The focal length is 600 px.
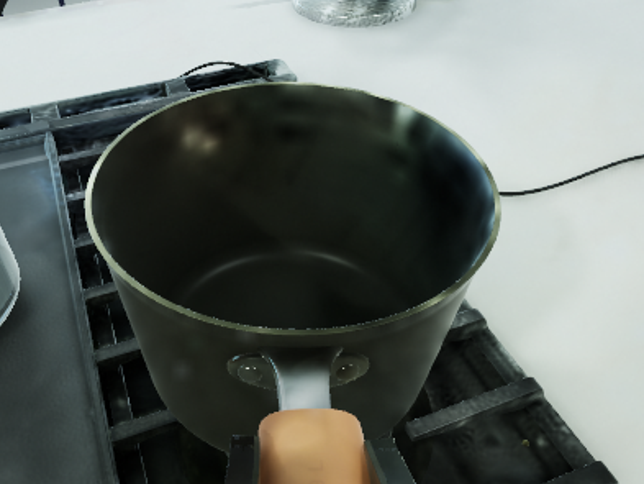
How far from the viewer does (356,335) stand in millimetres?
196

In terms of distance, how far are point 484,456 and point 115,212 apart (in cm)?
28.2

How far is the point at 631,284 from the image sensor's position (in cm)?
48.0

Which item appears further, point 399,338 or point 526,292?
point 526,292

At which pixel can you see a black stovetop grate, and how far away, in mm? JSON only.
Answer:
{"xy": [600, 483], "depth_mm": 331}

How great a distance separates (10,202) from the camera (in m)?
0.49

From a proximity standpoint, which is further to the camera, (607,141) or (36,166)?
(607,141)

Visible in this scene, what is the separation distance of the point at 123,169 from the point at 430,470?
26.7cm

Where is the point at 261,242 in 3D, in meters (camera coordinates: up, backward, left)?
(0.000, -0.371, 0.038)

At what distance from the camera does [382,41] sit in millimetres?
789

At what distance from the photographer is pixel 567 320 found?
0.45 meters

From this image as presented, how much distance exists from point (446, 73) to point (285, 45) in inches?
8.20

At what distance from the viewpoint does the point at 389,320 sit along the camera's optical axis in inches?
7.73

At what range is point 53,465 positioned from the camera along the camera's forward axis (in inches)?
12.90

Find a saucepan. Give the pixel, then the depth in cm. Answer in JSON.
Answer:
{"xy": [249, 217], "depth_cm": 35.8}

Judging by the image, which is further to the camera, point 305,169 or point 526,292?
point 526,292

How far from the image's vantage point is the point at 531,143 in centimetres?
62.1

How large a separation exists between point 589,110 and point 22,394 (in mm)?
614

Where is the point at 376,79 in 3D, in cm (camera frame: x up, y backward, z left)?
(19.1, -71.5, -6.2)
